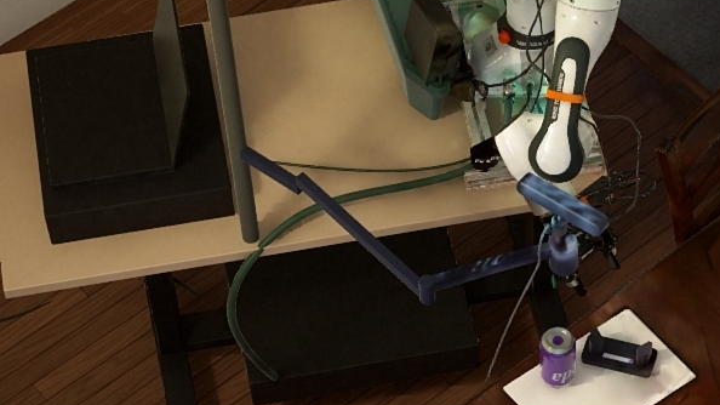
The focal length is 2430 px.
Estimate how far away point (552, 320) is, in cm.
540.4
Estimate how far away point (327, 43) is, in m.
5.022
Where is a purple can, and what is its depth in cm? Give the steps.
Position in the image: (563, 357)
Endpoints: (539, 358), (575, 358)
Size in the image = 575 - 539 = 36 px
Actual size ~ 6.6 cm
Distance from the camera = focal length * actual size / size in the image = 2430 * 6.6 / 36 = 445.5 cm
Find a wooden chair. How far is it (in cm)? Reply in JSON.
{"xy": [685, 198], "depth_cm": 469.3}
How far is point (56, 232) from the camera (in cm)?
468.8
